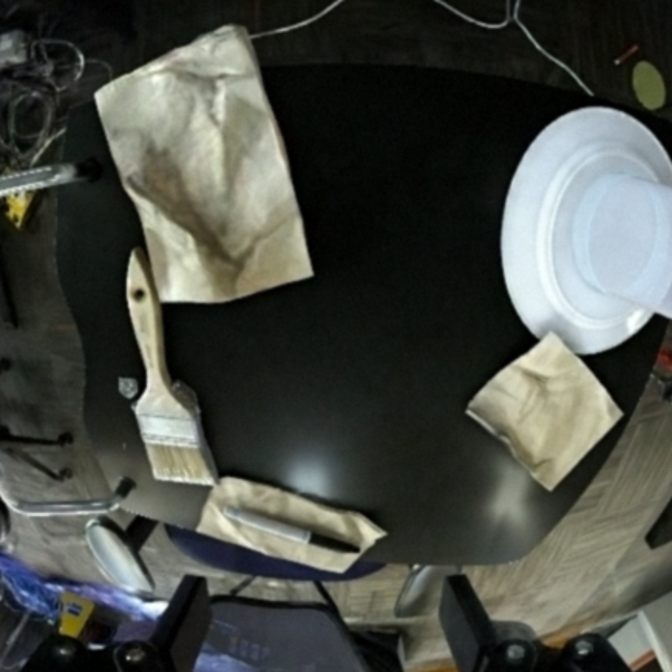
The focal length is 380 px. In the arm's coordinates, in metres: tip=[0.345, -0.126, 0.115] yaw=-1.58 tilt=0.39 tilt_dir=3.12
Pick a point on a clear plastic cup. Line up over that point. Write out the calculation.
Clear plastic cup: at (669, 232)
Where the gripper would land: (325, 369)
Error right in the picture: about 0.175 m
Error up in the picture: about 0.124 m
Picture right, in the arm's axes = (cos(yaw), sin(yaw)) = (cos(-1.58), sin(-1.58)) = (-0.009, -1.000)
Picture up, in the arm's axes = (-sin(yaw), cos(yaw)) = (1.000, -0.009)
Move = error right * picture right + error up * picture up = 0.175 * (-0.009, -1.000) + 0.124 * (1.000, -0.009) = (0.122, -0.176) m
Goal = tip + move = (0.345, -0.126) + (0.122, -0.176) = (0.467, -0.302) m
Distance to move = sqrt(0.122^2 + (-0.176)^2) = 0.214 m
Already lined up (within 0.02 m)? 0.214 >= 0.02, so no
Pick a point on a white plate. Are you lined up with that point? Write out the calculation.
White plate: at (564, 295)
Where the gripper would land: (325, 369)
Error right in the picture: about 0.166 m
Error up in the picture: about 0.062 m
Picture right, in the arm's axes = (cos(yaw), sin(yaw)) = (cos(-1.58), sin(-1.58)) = (-0.009, -1.000)
Picture up, in the arm's axes = (-sin(yaw), cos(yaw)) = (1.000, -0.009)
Move = error right * picture right + error up * picture up = 0.166 * (-0.009, -1.000) + 0.062 * (1.000, -0.009) = (0.061, -0.167) m
Goal = tip + move = (0.345, -0.126) + (0.061, -0.167) = (0.406, -0.293) m
Distance to move = sqrt(0.061^2 + (-0.167)^2) = 0.178 m
Lined up (within 0.02 m)? 0.178 >= 0.02, so no
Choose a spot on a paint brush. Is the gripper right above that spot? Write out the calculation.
Paint brush: at (164, 410)
Where the gripper would land: (325, 369)
Error right in the picture: about -0.122 m
Error up in the picture: about -0.032 m
Picture right, in the arm's axes = (cos(yaw), sin(yaw)) = (cos(-1.58), sin(-1.58)) = (-0.009, -1.000)
Picture up, in the arm's axes = (-sin(yaw), cos(yaw)) = (1.000, -0.009)
Move = error right * picture right + error up * picture up = -0.122 * (-0.009, -1.000) + (-0.032) * (1.000, -0.009) = (-0.031, 0.122) m
Goal = tip + move = (0.345, -0.126) + (-0.031, 0.122) = (0.314, -0.004) m
Distance to move = sqrt((-0.031)^2 + 0.122^2) = 0.126 m
Lined up (within 0.02 m)? 0.126 >= 0.02, so no
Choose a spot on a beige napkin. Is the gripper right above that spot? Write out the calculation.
Beige napkin: at (184, 121)
Where the gripper would land: (325, 369)
Error right in the picture: about -0.088 m
Error up in the picture: about 0.168 m
Picture right, in the arm's axes = (cos(yaw), sin(yaw)) = (cos(-1.58), sin(-1.58)) = (-0.009, -1.000)
Picture up, in the arm's axes = (-sin(yaw), cos(yaw)) = (1.000, -0.009)
Move = error right * picture right + error up * picture up = -0.088 * (-0.009, -1.000) + 0.168 * (1.000, -0.009) = (0.169, 0.086) m
Goal = tip + move = (0.345, -0.126) + (0.169, 0.086) = (0.514, -0.040) m
Distance to move = sqrt(0.169^2 + 0.086^2) = 0.190 m
Lined up (within 0.02 m)? 0.190 >= 0.02, so no
